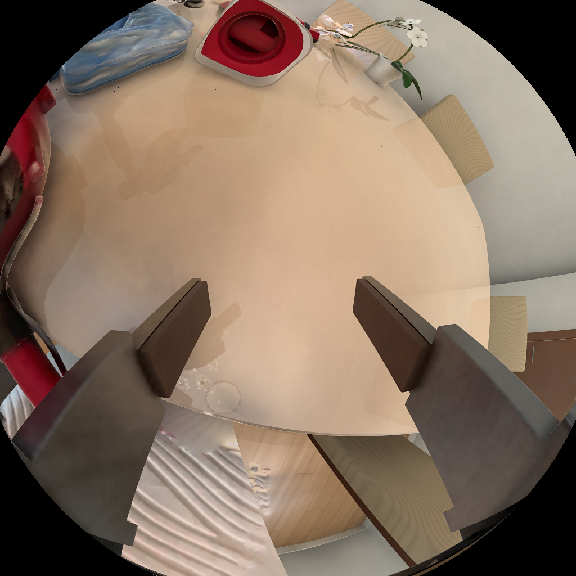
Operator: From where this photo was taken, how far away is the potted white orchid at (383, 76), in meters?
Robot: 0.359 meters
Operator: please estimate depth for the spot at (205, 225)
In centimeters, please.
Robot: 15.0 centimeters
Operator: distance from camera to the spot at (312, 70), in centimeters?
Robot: 25.3 centimeters
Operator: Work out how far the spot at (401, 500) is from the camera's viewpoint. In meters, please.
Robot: 0.197 meters
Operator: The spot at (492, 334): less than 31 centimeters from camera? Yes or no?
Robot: no
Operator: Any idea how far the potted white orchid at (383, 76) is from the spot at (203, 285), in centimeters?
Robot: 71.8 centimeters
